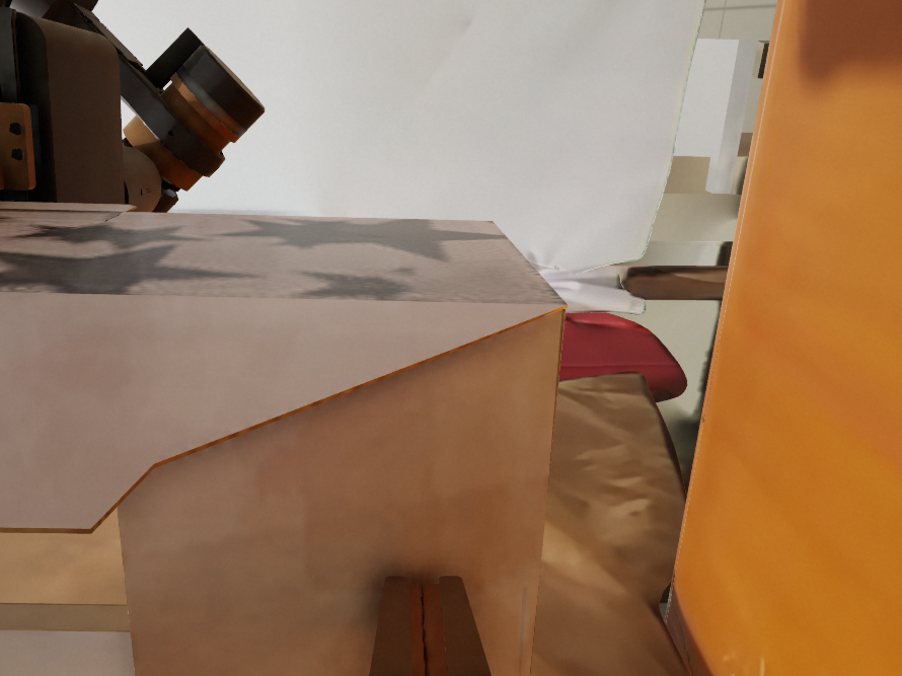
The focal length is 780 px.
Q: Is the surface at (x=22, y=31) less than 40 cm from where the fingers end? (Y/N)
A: Y
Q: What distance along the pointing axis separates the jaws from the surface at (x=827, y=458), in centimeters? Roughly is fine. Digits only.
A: 33
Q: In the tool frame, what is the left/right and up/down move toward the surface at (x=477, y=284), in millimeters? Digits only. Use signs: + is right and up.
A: (+12, +55)
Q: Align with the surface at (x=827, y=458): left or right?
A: right
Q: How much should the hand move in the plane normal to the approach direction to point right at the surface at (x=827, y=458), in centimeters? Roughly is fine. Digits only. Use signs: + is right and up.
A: (+27, -11)
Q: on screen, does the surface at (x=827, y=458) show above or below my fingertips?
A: above
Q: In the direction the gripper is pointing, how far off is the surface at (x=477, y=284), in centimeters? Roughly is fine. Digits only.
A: 3
